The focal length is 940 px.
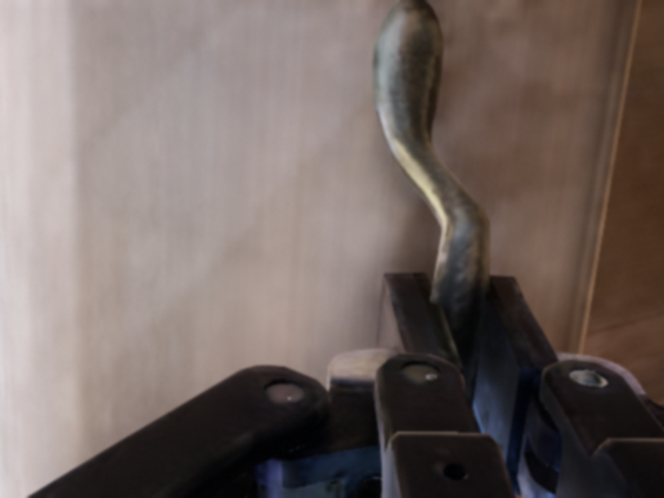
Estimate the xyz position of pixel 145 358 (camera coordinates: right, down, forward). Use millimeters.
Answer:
(-29, 17, 150)

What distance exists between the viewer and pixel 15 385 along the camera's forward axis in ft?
0.472

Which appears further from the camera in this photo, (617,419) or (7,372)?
(7,372)

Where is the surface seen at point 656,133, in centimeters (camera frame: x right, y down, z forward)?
(15.6, -5.6, 45.1)

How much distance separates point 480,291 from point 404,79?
0.038m

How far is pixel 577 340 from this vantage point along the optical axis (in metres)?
0.213

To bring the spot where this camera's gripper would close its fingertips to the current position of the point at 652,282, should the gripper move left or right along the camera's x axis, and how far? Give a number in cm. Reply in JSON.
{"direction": "right", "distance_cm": 14.5}

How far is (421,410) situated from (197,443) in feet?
0.090

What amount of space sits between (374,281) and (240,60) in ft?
0.165

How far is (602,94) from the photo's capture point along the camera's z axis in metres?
0.192

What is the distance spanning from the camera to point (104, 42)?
0.130m

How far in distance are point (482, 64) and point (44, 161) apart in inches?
3.17

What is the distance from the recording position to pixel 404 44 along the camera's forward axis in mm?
157

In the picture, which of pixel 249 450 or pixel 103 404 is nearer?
pixel 249 450

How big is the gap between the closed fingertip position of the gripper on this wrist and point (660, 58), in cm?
31.3

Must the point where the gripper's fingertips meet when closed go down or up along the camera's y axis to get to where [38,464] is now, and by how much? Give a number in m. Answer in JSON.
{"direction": "down", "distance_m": 0.019}

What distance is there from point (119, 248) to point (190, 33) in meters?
0.033

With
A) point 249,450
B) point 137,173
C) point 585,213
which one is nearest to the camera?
point 249,450

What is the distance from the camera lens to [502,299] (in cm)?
15.6

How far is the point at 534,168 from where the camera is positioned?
18.7 cm

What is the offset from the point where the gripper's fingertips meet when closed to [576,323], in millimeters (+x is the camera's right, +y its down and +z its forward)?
(34, 1, 39)

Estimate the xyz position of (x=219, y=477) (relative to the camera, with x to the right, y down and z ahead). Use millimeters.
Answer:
(-12, 25, 104)

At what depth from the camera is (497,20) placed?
17.0 cm

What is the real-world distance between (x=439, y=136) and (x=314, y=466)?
0.075 m

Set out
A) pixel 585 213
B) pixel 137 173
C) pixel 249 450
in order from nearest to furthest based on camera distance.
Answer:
pixel 249 450
pixel 137 173
pixel 585 213

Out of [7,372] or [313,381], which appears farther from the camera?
[7,372]

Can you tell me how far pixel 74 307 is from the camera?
0.460ft
